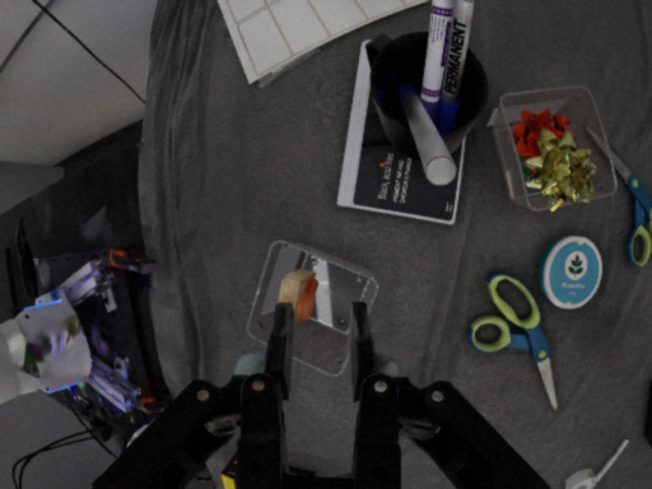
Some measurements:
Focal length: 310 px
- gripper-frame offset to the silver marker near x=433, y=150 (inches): 2.0 to the right; 2.7 up; 1.3 forward
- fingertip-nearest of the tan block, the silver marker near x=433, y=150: silver marker
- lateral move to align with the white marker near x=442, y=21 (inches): 3.0 to the right
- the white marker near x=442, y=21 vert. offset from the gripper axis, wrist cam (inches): 5.7 up
